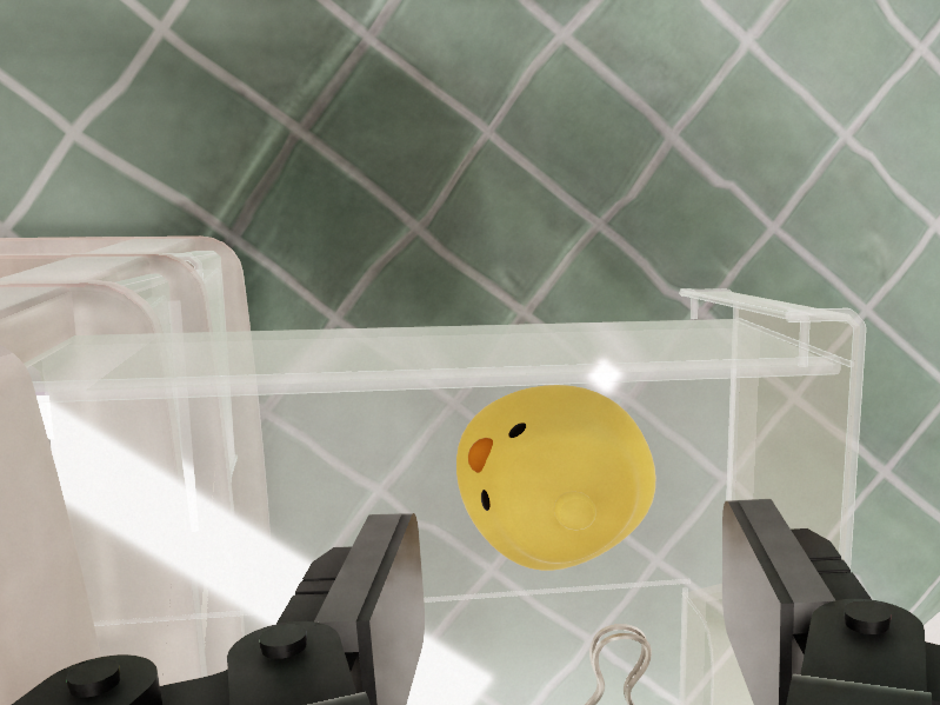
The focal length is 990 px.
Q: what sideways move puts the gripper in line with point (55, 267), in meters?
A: 0.113 meters to the left
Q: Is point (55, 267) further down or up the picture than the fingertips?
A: up
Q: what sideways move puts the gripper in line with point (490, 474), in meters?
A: 0.015 meters to the left
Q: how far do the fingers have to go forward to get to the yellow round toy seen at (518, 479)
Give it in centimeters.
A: around 3.1 centimeters
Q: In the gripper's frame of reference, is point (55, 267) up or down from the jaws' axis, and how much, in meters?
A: 0.036 meters up
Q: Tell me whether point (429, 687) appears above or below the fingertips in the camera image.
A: below
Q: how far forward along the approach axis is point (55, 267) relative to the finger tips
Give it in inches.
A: around 3.3 inches
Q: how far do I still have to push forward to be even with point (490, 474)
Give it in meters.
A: around 0.037 meters
